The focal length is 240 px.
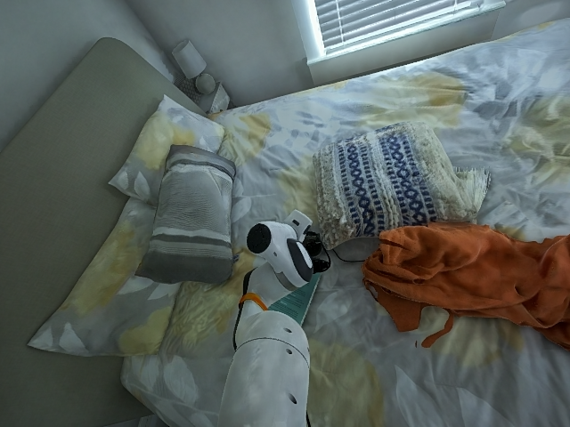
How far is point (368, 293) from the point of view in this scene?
77.3cm

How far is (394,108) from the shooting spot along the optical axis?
1.118m

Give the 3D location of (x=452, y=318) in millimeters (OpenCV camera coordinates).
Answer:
(460, 289, 662)

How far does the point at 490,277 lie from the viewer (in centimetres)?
64.1

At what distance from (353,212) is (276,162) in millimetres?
543

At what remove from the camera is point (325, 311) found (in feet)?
2.578

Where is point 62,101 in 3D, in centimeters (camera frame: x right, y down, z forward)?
(-93.8, -47.2, 101.9)

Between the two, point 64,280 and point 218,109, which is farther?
point 218,109

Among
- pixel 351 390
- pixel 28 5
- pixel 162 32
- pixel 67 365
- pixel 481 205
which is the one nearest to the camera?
pixel 351 390

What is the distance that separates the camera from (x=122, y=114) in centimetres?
120.3

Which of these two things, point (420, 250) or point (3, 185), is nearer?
point (420, 250)

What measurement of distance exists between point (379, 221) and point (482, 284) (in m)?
0.303

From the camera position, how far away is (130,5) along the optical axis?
1.486m

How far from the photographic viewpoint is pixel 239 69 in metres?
1.780

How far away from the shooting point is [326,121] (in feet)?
4.033

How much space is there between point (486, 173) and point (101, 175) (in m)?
1.517

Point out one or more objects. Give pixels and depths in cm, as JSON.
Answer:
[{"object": "grey striped cushion", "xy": [191, 242], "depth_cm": 93.1}, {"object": "floral pillow", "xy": [161, 129], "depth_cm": 117.9}, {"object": "bedside lamp", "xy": [184, 50], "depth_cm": 154.6}, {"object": "orange blanket", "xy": [524, 287], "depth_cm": 61.7}]

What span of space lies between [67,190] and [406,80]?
1561mm
